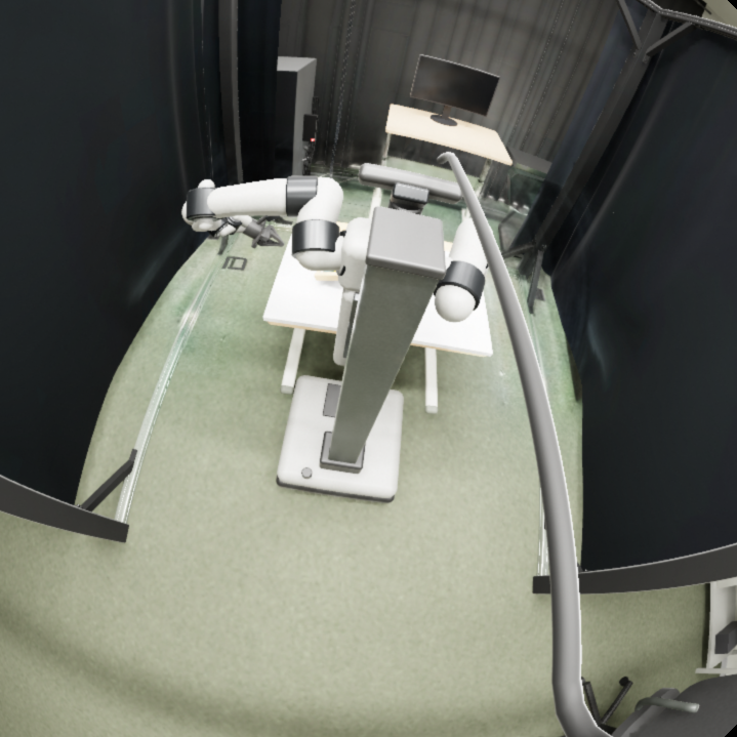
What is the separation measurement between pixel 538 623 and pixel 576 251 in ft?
6.990

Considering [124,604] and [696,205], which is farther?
[124,604]

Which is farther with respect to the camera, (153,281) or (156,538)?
(153,281)

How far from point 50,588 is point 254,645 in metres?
1.011

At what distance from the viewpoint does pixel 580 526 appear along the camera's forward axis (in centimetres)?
152.0

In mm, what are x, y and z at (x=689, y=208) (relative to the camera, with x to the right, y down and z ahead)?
(1321, -651, 938)

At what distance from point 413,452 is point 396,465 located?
26.1cm

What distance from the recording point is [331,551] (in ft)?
4.365

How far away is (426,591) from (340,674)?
20.13 inches

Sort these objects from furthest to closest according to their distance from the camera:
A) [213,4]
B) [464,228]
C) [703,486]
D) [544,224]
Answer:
1. [544,224]
2. [213,4]
3. [703,486]
4. [464,228]

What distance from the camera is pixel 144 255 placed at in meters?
1.402

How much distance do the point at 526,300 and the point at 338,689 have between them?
2.418 metres

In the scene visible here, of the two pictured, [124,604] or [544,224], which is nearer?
[124,604]

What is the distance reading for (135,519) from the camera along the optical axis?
122.9 centimetres

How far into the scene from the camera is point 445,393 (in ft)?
5.919

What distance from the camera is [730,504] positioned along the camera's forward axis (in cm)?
63.0

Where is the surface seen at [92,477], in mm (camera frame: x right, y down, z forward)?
(-1285, 511, 1266)

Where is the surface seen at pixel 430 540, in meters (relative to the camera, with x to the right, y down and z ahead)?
(0.269, 0.746, 1.412)

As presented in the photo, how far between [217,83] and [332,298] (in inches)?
58.23

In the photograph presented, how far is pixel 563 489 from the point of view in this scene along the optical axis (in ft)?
0.505

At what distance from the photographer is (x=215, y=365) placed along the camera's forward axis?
5.495 feet

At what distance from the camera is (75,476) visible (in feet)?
3.607

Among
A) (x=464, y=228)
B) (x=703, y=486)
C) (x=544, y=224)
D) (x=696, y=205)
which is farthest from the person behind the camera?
(x=544, y=224)
